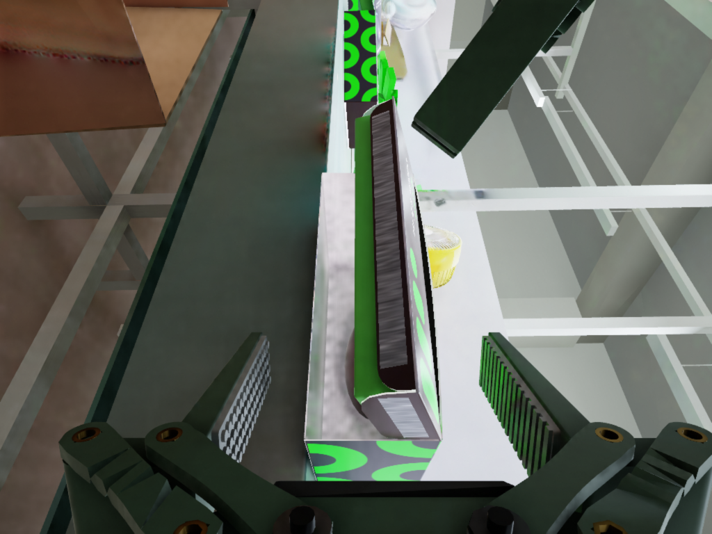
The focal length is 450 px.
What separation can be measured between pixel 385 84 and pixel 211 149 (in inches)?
49.29

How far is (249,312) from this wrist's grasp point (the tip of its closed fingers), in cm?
10.0

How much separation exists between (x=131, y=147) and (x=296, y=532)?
1.73 meters

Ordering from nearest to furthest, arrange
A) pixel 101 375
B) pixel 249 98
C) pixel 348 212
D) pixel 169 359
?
pixel 169 359, pixel 348 212, pixel 249 98, pixel 101 375

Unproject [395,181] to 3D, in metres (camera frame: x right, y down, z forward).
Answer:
(0.017, -0.037, 0.198)

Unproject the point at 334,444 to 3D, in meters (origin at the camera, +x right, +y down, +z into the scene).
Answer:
(-0.009, 0.073, 0.186)

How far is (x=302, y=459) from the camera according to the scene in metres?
0.21

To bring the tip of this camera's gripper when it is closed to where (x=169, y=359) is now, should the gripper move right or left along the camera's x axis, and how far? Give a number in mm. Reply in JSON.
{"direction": "left", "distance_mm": 111}

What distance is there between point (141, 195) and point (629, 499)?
1141 mm

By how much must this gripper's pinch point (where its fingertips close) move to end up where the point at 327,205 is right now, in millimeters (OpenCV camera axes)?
(-26, -75, 96)

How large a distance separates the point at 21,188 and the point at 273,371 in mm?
1124

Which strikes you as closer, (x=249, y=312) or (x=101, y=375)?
(x=249, y=312)

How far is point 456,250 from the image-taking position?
108.0cm

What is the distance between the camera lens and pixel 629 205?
1.04 metres

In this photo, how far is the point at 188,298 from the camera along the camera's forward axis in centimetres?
27.9

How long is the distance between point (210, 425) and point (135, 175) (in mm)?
1144

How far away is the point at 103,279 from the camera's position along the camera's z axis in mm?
1255

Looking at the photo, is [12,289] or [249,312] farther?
[12,289]

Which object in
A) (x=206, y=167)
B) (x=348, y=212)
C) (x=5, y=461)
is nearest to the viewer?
(x=348, y=212)

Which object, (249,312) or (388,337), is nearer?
(388,337)

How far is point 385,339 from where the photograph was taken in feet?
0.51

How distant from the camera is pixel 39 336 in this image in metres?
0.81

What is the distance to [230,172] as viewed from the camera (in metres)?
0.36

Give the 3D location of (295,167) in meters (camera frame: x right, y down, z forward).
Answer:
(-0.048, -0.079, 0.362)

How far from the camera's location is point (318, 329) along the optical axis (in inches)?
9.77

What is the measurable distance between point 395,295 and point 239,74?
15.43 inches

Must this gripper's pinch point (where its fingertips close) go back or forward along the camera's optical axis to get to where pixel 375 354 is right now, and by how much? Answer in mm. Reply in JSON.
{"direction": "back", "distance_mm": 44}
